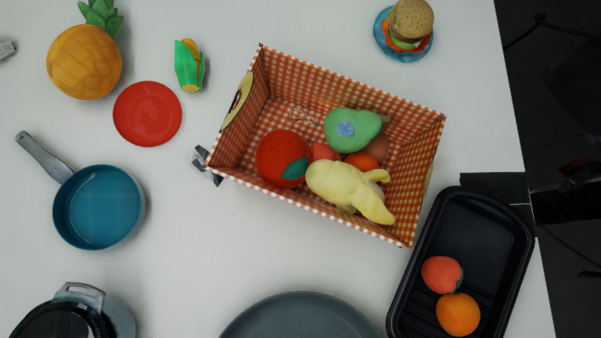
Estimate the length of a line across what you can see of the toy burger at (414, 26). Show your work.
Physical size ~ 7.9 cm
Edge pixels: (381, 26), (432, 26)
Apparent size = 432 - 381 = 51 px
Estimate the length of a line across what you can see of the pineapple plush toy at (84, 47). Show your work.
Physical size ~ 13.3 cm
Edge pixels: (82, 99), (87, 4)
Apparent size = sqrt((87 - 82)**2 + (99 - 4)**2) = 95 px
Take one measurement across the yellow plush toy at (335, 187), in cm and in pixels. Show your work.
Physical size ~ 10.7 cm
Edge pixels: (306, 182), (384, 197)
Apparent size = sqrt((384 - 306)**2 + (197 - 182)**2) = 79 px
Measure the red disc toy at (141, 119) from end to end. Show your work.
Physical size ~ 9.6 cm
Edge pixels: (123, 138), (171, 90)
Apparent size = sqrt((171 - 123)**2 + (138 - 90)**2) = 68 px
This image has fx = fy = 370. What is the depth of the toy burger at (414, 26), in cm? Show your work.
Depth = focal length * physical size / apparent size = 370 * 7.9 / 51 = 57.3 cm
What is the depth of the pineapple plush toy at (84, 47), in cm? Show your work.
Depth = focal length * physical size / apparent size = 370 * 13.3 / 95 = 51.8 cm
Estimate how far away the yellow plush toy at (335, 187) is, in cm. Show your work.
Depth = focal length * physical size / apparent size = 370 * 10.7 / 79 = 50.1 cm
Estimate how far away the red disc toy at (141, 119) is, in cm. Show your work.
Depth = focal length * physical size / apparent size = 370 * 9.6 / 68 = 52.2 cm
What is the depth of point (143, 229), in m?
0.518
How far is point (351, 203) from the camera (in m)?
0.466
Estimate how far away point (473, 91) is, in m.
0.600
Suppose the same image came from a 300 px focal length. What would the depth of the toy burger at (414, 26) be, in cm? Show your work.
Depth = focal length * physical size / apparent size = 300 * 7.9 / 51 = 46.5 cm
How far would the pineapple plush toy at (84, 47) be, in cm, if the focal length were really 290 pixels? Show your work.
Depth = focal length * physical size / apparent size = 290 * 13.3 / 95 = 40.6 cm
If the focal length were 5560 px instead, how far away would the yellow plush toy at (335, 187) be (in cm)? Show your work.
Depth = focal length * physical size / apparent size = 5560 * 10.7 / 79 = 753.1 cm
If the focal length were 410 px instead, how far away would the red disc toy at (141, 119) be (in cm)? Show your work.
Depth = focal length * physical size / apparent size = 410 * 9.6 / 68 = 57.9 cm
